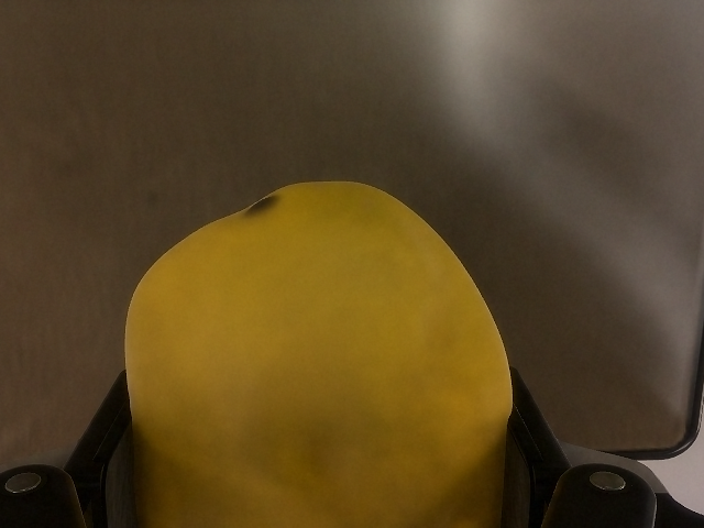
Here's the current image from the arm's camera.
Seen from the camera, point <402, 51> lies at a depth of 0.218 metres.
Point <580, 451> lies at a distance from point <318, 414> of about 0.040 metres.
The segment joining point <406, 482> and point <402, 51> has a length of 0.136 metres.
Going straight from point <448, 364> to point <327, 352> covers 0.018 metres.
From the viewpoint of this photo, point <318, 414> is 0.110 metres away.
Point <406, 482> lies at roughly 0.111 metres from the camera.
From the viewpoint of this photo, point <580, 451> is 0.121 metres away.
